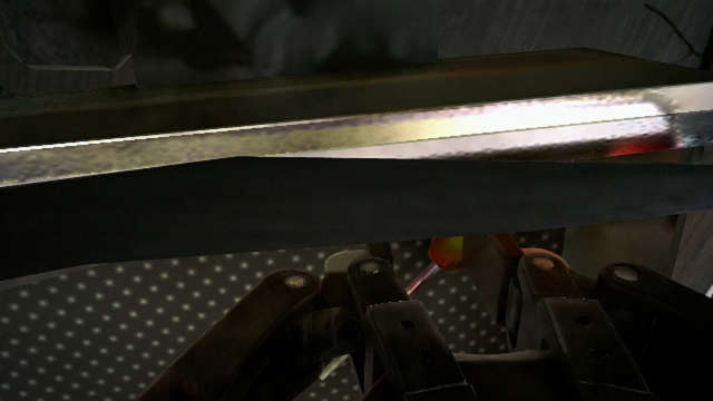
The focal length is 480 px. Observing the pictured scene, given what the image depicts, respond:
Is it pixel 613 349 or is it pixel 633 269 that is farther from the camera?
pixel 633 269

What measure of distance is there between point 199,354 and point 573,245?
6.40 inches

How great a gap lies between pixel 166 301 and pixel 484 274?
11.9 cm

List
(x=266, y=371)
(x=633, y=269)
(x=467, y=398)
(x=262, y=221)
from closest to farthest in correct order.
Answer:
(x=262, y=221) < (x=467, y=398) < (x=266, y=371) < (x=633, y=269)

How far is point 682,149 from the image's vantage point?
139 mm

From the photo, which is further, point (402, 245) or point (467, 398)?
point (402, 245)

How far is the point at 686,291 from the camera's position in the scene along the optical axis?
111 millimetres

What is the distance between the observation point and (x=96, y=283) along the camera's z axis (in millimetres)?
177

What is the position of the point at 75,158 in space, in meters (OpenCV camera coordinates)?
(-0.061, -0.009, 0.104)

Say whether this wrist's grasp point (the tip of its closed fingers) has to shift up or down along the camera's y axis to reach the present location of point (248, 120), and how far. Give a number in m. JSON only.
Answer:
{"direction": "up", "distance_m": 0.030}

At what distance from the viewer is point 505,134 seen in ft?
0.387

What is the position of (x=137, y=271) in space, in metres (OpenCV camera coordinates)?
(-0.081, 0.026, 0.178)

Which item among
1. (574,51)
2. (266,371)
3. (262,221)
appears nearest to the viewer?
(262,221)

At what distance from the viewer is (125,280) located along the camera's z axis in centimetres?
17.8

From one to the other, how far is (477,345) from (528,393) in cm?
14.0

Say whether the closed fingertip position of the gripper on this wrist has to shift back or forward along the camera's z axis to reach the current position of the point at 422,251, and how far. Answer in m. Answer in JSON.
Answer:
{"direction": "forward", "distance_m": 0.026}

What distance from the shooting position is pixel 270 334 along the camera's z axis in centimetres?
9.7

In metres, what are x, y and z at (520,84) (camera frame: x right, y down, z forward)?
(0.045, -0.032, 0.132)

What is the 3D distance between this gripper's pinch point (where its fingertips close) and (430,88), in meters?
0.055

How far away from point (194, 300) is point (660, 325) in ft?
0.501

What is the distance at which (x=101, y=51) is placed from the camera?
0.090 metres

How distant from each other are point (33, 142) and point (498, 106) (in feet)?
0.344

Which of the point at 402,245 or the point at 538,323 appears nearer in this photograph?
the point at 538,323

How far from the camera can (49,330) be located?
0.182 metres

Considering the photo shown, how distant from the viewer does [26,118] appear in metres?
0.127

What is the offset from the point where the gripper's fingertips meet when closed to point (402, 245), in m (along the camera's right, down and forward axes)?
(-0.004, 0.006, 0.024)
